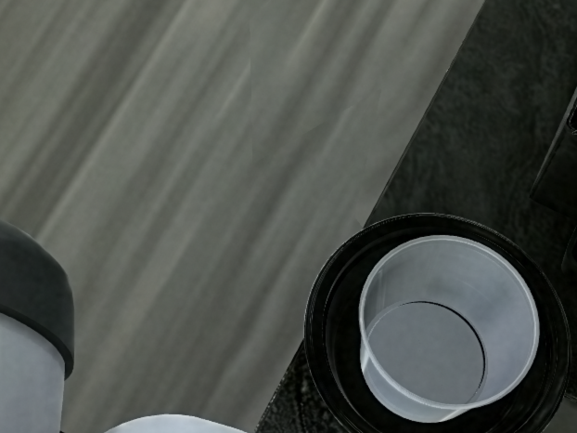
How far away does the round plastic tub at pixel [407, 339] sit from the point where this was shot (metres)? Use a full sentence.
The camera is separated from the round plastic tub at pixel [407, 339] by 1.31 metres.
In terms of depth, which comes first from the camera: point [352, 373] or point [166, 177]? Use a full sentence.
Between point [352, 373] and point [166, 177], the one closer to the camera is point [352, 373].
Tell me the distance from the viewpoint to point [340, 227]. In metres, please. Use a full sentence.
Looking through the camera, point [340, 227] is about 2.29 metres away.
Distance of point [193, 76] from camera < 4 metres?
yes
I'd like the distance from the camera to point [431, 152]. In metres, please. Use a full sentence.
From the lens, point [431, 152] is about 1.37 metres away.
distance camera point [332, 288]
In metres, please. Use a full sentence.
Point [332, 288] lies at roughly 1.28 metres from the camera.
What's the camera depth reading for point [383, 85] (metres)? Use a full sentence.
The camera's distance to point [383, 85] comes out to 2.37 metres.
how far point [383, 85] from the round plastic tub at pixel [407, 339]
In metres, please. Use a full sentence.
The actual distance between point [383, 85] and the round plastic tub at pixel [407, 339] is close to 1.09 metres.
